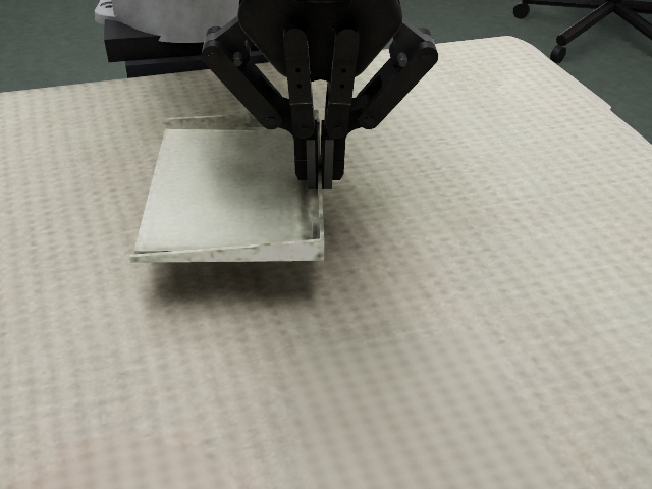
> How far is it from the spot at 560,418 over to the spot at 511,452 (m)?
~0.04 metres
> What depth would a depth sensor at the camera report for the spot at 511,452 (m)?
About 0.36 metres from the camera.
> Which is farther away in this picture, the spot at 196,152 or the spot at 304,486?
It would be the spot at 196,152.
> Is the spot at 433,430 out past 0.9 metres from the camera? Yes or no?
No
